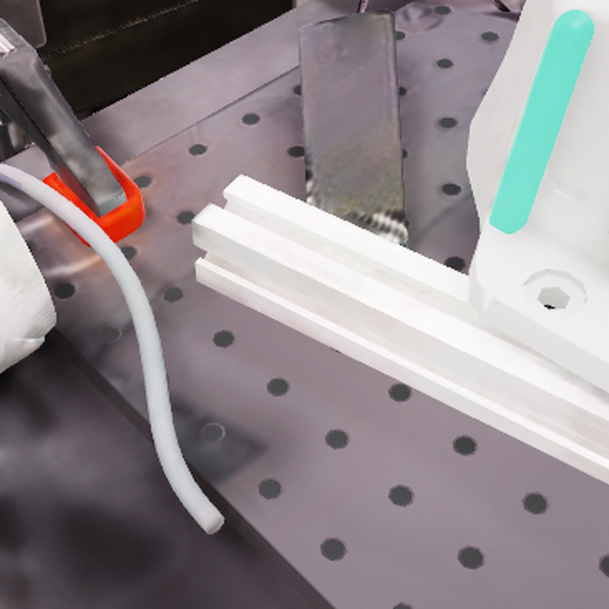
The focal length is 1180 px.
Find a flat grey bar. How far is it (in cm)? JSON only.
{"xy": [372, 203], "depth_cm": 38.8}
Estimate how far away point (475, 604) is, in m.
0.303
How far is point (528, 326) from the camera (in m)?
0.311
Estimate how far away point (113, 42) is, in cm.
90.2
